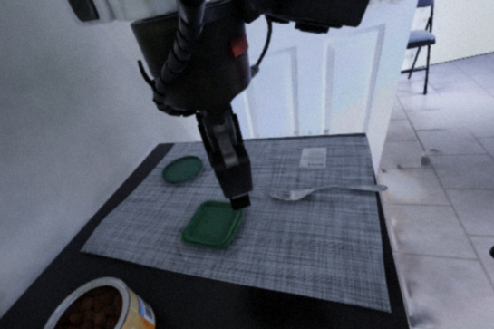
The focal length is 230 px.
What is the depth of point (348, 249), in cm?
28.7
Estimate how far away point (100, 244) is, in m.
0.38
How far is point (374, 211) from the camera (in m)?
0.32
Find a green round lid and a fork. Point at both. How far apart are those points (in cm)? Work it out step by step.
Green round lid: at (173, 173), depth ≈ 49.0 cm
Fork: at (295, 194), depth ≈ 37.3 cm
Gap across the image ≈ 23.8 cm
Depth gap = 49.0 − 37.3 = 11.7 cm
Distance = √(gap across the image² + depth gap²) = √(23.8² + 11.7²) = 26.5 cm
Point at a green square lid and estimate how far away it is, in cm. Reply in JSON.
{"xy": [215, 220], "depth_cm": 36.5}
